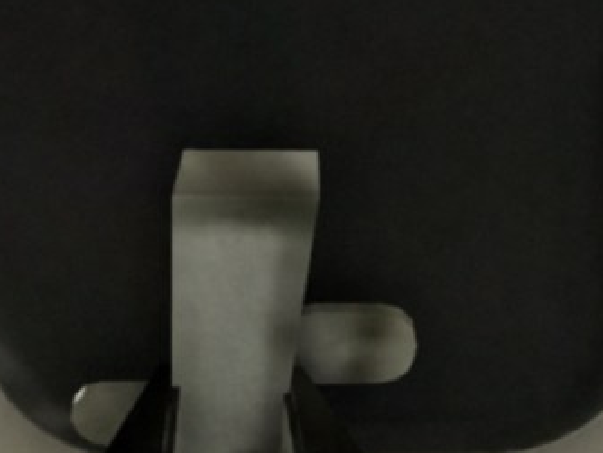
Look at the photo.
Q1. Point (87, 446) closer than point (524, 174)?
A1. nope

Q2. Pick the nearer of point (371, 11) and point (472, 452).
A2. point (371, 11)

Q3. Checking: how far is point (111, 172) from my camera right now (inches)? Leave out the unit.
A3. 3.6

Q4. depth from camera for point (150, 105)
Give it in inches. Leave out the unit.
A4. 3.5

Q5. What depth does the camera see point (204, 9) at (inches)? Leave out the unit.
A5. 3.3

